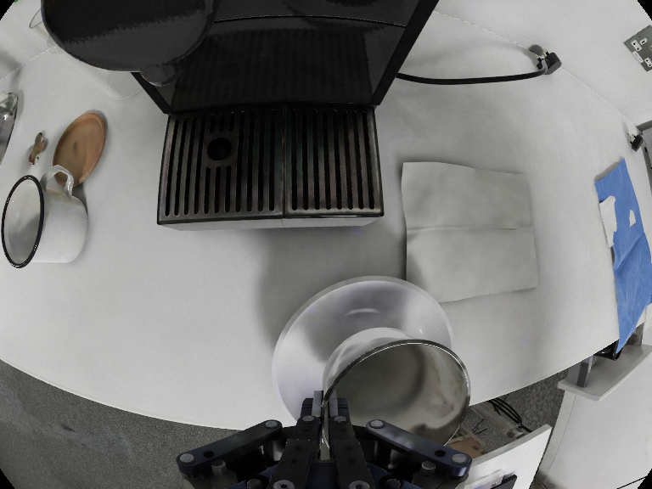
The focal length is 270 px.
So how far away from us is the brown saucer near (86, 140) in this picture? About 9.0 inches.
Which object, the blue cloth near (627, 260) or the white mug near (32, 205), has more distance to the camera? The blue cloth.
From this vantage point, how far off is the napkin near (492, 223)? About 10.8 inches.
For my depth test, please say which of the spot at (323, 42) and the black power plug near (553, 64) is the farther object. The black power plug near (553, 64).
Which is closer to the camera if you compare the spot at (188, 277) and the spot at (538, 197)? The spot at (188, 277).
